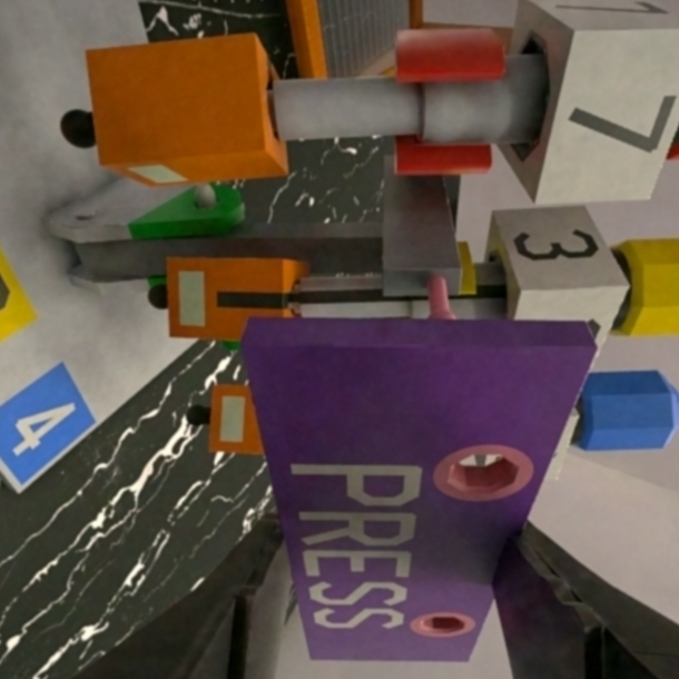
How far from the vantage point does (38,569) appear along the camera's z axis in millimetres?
292

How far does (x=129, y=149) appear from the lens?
14.5 centimetres

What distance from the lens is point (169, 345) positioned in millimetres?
319

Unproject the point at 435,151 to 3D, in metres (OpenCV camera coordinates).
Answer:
(0.028, -0.055, 0.152)

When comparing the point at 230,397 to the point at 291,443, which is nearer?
the point at 291,443

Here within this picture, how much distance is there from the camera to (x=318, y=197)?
0.44 metres

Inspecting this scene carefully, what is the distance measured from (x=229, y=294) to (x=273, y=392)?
125mm

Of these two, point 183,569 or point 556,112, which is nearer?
point 556,112

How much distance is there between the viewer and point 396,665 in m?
0.60

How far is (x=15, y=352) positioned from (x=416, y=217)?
18.6 centimetres

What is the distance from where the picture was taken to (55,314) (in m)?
0.25

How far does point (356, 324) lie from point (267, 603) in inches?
2.16

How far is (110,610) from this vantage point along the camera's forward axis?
35.3 centimetres

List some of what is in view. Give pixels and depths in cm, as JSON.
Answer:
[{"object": "orange box", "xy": [185, 89], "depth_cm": 14.2}, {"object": "sign board", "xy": [314, 384], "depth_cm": 7.5}, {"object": "white cube numbered seven", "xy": [618, 90], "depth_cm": 13.2}]

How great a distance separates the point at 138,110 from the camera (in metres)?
0.14

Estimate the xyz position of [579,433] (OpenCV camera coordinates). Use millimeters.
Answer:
(108, 42, 227)

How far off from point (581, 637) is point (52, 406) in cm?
25.7

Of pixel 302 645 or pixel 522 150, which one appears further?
pixel 302 645
